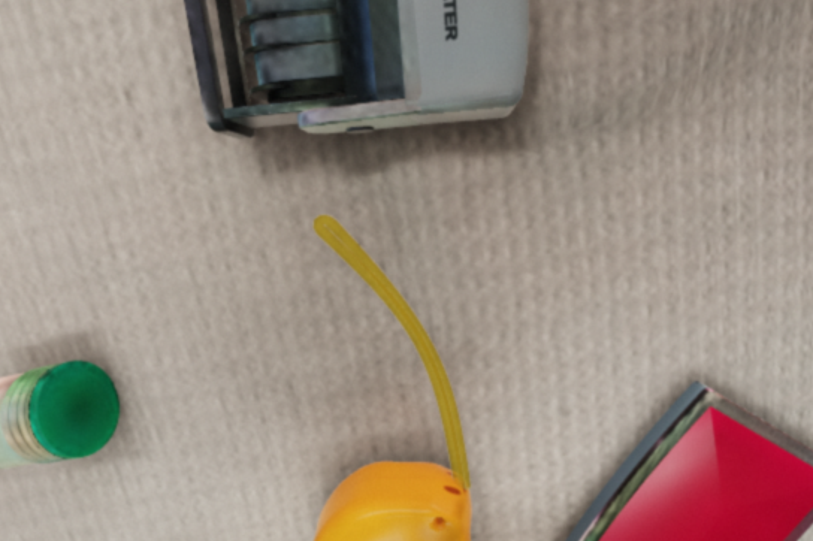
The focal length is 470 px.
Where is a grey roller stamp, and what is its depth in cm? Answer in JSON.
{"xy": [426, 23], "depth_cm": 14.7}
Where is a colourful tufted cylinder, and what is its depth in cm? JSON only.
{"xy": [39, 429], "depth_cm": 16.6}
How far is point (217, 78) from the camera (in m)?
0.15
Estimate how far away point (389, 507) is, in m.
0.17
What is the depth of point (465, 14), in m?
0.15
